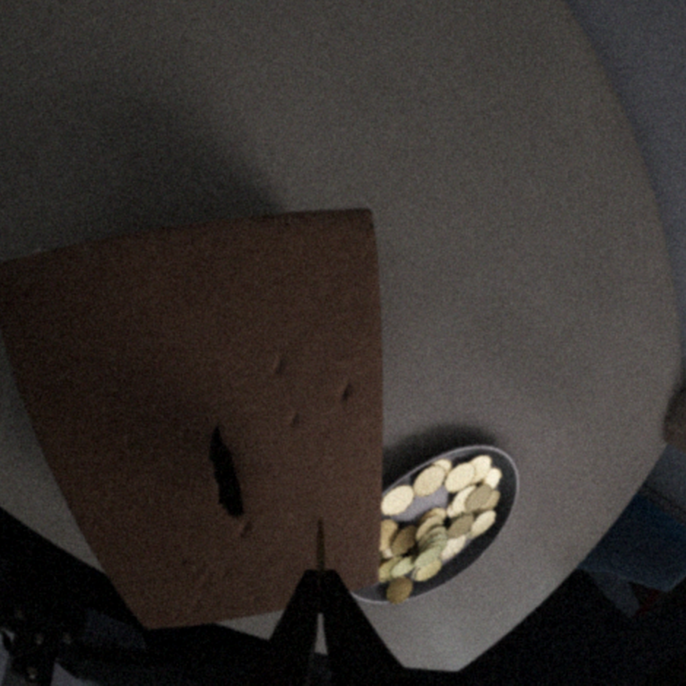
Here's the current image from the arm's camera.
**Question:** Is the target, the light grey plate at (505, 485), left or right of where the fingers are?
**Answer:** Right

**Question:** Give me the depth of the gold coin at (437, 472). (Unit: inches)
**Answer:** 11.9 in

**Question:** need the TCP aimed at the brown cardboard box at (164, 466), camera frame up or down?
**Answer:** Up

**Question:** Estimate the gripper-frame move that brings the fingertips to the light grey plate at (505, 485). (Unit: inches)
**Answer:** Right 7.9 in; down 4.9 in; forward 8.0 in

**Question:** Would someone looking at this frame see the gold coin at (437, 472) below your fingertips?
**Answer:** No

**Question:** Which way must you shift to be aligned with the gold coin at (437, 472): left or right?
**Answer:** Right

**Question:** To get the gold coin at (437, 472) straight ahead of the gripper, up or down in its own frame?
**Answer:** Down

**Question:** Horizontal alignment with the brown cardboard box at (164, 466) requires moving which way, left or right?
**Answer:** Left

